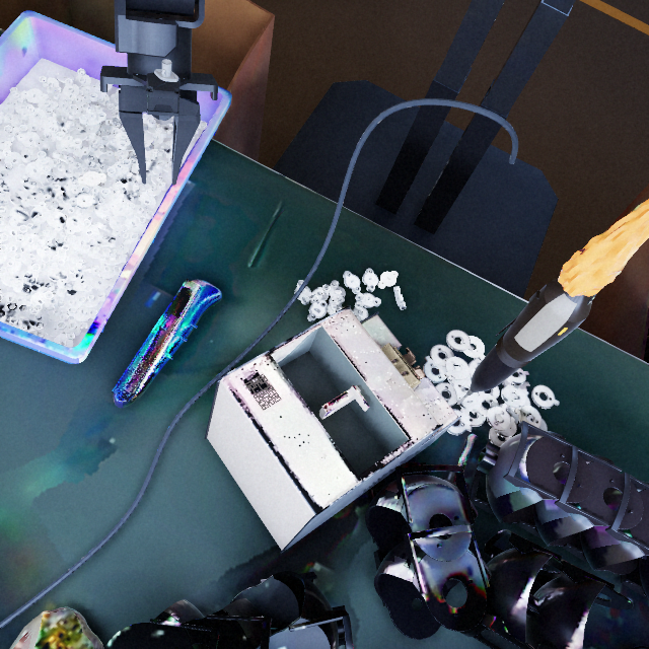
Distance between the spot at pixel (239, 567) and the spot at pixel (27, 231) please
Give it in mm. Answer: 385 mm
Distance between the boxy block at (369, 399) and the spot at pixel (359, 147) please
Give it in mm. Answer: 203 mm
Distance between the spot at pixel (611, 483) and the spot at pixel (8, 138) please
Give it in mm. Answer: 689 mm
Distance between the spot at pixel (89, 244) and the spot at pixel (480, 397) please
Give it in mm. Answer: 431 mm
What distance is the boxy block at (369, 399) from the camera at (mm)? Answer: 557 mm
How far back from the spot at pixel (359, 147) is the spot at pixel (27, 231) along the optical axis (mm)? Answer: 131 mm
